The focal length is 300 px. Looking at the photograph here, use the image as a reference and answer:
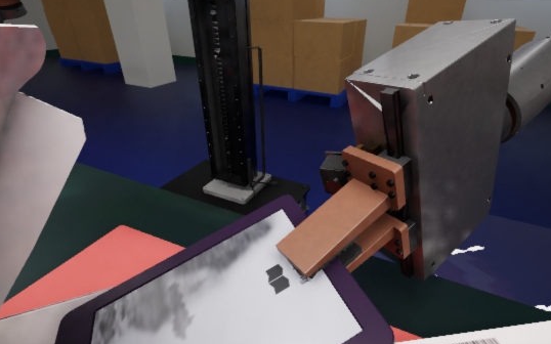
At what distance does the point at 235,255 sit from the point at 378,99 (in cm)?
11.7

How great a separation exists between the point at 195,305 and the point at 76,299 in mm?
96

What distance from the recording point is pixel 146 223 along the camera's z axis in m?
0.326

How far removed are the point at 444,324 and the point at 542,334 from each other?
58 mm

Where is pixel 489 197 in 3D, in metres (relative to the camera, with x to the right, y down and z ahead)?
(0.158, 0.019, 0.214)

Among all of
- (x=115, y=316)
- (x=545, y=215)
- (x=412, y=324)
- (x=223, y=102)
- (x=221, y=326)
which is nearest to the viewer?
(x=221, y=326)

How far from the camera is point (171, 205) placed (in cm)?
35.5

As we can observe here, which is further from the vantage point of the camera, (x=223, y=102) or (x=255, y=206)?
(x=255, y=206)

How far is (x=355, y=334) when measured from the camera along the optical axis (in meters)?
0.120

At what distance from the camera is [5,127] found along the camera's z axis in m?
0.145

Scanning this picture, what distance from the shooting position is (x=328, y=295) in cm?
13.8

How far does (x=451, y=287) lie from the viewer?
0.794ft

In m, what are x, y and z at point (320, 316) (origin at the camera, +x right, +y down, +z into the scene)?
(0.020, 0.065, 0.131)

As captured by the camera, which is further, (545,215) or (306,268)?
(545,215)

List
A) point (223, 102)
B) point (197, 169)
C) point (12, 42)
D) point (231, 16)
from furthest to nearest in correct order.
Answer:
point (197, 169) > point (223, 102) > point (231, 16) > point (12, 42)

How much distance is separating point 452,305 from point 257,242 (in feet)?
0.556

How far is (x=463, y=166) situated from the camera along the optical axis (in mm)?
174

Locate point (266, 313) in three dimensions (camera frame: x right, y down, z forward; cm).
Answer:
(-0.4, 6.7, 14.2)

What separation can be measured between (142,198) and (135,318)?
0.730ft

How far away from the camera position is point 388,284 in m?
0.247

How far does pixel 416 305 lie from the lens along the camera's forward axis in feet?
0.747

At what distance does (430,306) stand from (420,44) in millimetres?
192

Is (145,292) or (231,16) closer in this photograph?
(145,292)
